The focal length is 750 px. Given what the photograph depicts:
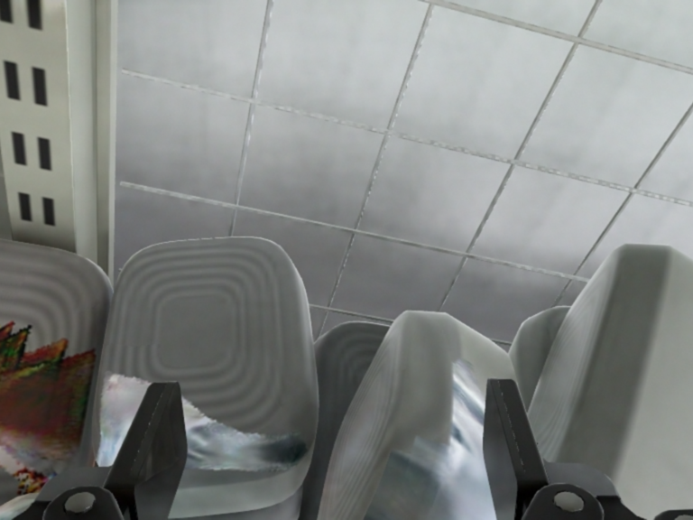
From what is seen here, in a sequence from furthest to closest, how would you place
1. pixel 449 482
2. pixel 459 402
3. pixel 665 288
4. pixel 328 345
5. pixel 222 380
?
pixel 328 345
pixel 222 380
pixel 665 288
pixel 459 402
pixel 449 482

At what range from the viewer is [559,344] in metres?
0.314

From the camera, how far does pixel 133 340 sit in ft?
0.996

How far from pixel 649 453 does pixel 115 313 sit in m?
0.212

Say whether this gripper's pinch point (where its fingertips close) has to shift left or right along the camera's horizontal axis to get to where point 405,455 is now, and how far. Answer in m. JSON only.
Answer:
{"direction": "right", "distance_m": 0.019}

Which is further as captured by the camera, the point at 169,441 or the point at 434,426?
the point at 434,426

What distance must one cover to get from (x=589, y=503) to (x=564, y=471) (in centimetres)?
1.5

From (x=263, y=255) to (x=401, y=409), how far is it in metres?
0.140

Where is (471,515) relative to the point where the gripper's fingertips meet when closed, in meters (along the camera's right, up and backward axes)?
(0.037, -0.038, -0.026)

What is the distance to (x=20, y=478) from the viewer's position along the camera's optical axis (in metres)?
0.290

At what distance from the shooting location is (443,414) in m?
0.223

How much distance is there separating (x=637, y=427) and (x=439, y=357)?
6.7cm

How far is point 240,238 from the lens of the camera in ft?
1.156

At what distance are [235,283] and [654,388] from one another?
0.176 meters

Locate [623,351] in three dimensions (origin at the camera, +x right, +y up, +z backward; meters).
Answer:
(0.092, -0.030, -0.245)

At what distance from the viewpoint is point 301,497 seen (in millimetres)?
324

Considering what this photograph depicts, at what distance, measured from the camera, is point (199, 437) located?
0.884 feet

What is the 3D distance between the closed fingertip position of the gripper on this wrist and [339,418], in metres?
0.171

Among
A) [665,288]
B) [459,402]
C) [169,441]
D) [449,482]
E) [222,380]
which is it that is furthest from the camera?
[222,380]

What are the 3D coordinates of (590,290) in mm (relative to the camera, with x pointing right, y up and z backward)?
(98, -12, -299)

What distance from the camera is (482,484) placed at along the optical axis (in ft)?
0.686

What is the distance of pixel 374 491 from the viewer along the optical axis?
0.208 meters

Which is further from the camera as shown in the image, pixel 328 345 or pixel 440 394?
pixel 328 345

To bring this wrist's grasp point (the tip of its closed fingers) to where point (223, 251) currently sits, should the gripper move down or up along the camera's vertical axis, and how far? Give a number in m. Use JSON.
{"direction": "up", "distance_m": 0.037}

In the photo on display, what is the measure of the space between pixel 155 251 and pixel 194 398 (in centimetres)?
9.0

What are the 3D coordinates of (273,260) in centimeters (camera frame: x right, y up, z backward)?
(-3.3, 0.0, -34.1)
